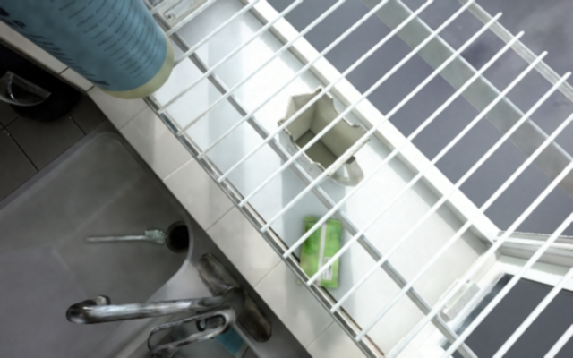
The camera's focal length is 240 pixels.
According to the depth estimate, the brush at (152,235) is 81 cm from the camera.
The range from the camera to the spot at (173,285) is 56 cm.
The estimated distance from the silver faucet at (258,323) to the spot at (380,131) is 51 cm.
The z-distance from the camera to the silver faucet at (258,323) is 55 cm.
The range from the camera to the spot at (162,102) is 54 cm.
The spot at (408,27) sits 22 cm from the camera.
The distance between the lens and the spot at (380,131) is 51 cm.
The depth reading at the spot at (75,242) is 82 cm.
